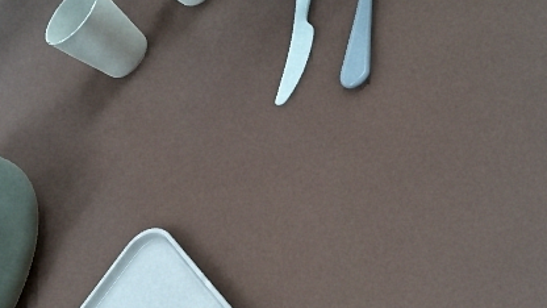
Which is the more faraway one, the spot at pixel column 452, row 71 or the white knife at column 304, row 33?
The white knife at column 304, row 33
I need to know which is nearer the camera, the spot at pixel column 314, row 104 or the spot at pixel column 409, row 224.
The spot at pixel column 409, row 224
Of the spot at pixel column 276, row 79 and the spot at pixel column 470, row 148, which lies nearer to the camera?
The spot at pixel column 470, row 148
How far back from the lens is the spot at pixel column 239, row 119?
About 0.473 meters
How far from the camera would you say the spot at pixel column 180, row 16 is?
About 0.602 meters
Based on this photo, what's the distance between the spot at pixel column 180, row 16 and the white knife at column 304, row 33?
About 0.189 meters
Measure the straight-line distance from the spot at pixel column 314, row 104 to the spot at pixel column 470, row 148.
About 0.127 meters
